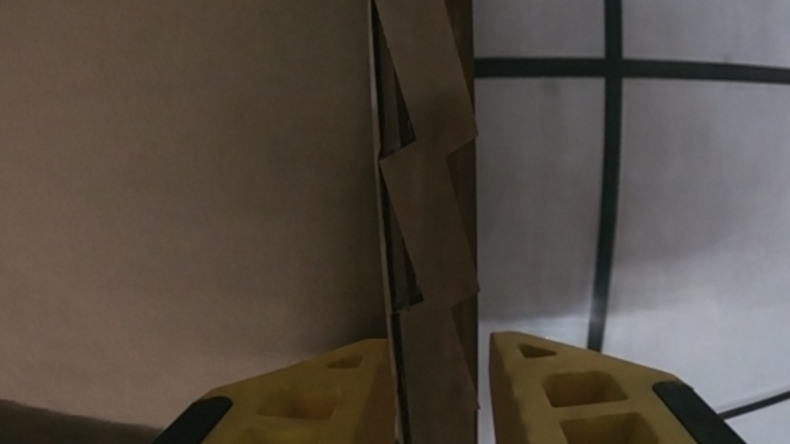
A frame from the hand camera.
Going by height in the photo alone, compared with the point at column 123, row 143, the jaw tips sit lower.
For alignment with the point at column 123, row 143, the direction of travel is left.
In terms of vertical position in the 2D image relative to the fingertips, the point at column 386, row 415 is further down.
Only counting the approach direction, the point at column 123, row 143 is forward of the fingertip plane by 1.3 centimetres.
